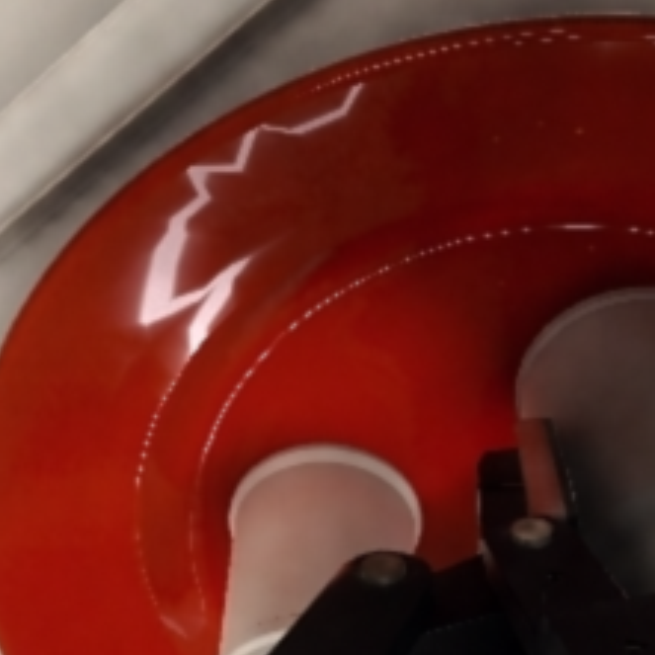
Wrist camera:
Question: Range to the grey pepper shaker located at (626,386)?
[a] 4.0 cm
[b] 15.3 cm
[c] 7.8 cm
Answer: b

Question: Depth to point (155,250), please.
[a] 17.6 cm
[b] 9.1 cm
Answer: a

Question: Quick one: depth of point (410,360)?
[a] 6.2 cm
[b] 11.3 cm
[c] 3.4 cm
[d] 20.6 cm
Answer: d

